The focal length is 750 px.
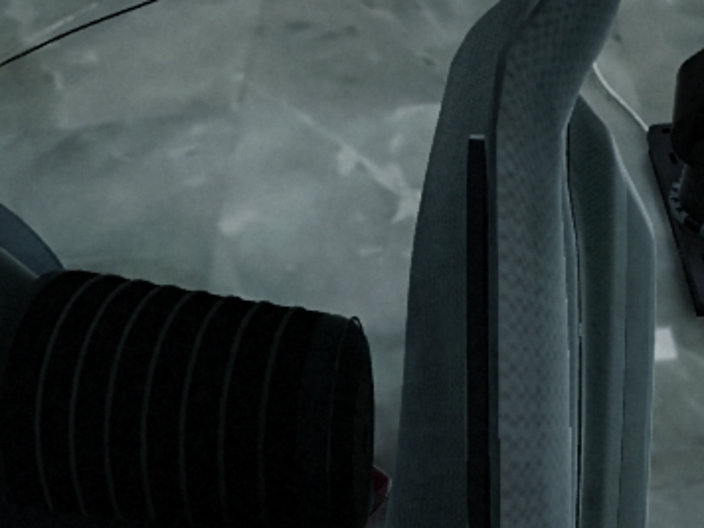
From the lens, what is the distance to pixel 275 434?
0.12m

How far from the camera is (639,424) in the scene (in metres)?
0.28

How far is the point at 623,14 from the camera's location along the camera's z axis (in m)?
0.77

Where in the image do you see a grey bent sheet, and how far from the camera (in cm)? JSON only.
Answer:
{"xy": [556, 236], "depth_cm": 10.8}

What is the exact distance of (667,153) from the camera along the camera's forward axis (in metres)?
0.60

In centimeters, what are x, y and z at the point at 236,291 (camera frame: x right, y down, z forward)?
(-9.6, 2.3, 61.8)

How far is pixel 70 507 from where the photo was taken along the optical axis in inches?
4.92

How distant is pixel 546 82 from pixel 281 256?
0.54m

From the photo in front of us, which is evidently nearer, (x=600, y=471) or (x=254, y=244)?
(x=600, y=471)

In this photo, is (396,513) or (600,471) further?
(396,513)

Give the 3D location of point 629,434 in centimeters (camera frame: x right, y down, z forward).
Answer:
(10.0, 6.5, 25.9)

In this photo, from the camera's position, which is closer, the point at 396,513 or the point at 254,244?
the point at 396,513

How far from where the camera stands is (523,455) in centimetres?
8.8

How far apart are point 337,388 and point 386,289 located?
1.558 feet

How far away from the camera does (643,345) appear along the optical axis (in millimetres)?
287

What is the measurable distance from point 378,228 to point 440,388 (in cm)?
42.5

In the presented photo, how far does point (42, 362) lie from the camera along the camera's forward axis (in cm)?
12.5

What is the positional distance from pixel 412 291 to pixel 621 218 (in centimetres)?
7.8
